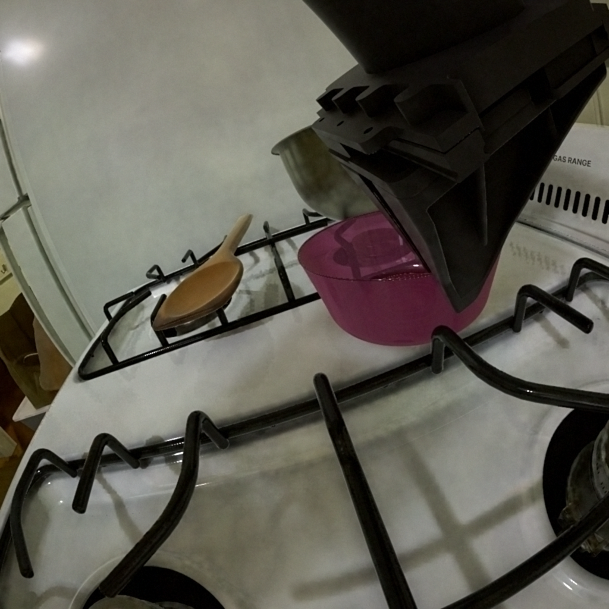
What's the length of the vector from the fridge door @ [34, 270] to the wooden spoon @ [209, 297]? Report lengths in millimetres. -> Somewhere around 494 mm.
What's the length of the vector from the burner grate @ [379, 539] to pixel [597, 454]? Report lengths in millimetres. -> Somewhere around 106 mm.
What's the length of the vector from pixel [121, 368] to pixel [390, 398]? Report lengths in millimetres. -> Somewhere around 226 mm.
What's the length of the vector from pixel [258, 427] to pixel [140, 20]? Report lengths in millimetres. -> Somewhere around 600 mm.
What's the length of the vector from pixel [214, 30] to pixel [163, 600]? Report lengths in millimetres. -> Somewhere around 671 mm.
